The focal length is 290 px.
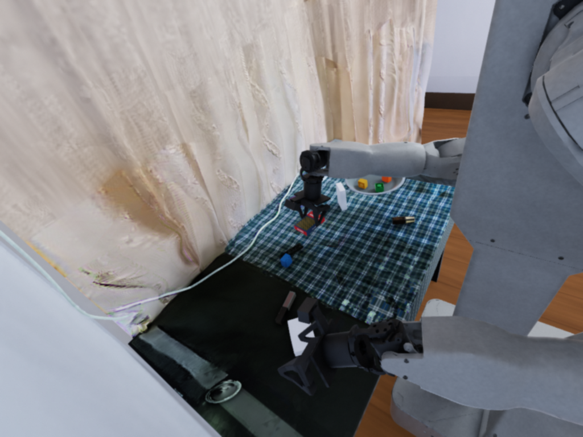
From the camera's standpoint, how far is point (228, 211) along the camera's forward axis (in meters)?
1.03

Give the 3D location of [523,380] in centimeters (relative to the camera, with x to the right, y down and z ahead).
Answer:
(29.7, 20.7, 36.9)

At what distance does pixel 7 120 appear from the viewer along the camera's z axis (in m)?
0.53

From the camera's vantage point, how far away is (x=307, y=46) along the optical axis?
114.9cm

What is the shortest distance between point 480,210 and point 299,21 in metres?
0.94

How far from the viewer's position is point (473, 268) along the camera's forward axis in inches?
25.44

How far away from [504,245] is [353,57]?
3.300ft

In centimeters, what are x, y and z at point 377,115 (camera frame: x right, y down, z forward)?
(48.2, -58.1, 162.4)

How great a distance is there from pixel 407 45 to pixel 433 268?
984 mm

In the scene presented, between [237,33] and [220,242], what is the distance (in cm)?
66.5

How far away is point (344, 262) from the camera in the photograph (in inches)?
36.08

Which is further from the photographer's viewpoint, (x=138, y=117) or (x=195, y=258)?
(x=195, y=258)

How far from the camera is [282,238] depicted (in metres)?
1.06

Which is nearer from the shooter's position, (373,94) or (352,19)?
(352,19)

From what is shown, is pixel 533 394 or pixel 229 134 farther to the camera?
pixel 229 134

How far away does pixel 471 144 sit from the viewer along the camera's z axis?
486 mm

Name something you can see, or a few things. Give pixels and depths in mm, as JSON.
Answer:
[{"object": "white cord", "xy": [102, 317], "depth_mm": 750}]

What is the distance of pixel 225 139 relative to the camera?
0.94 m
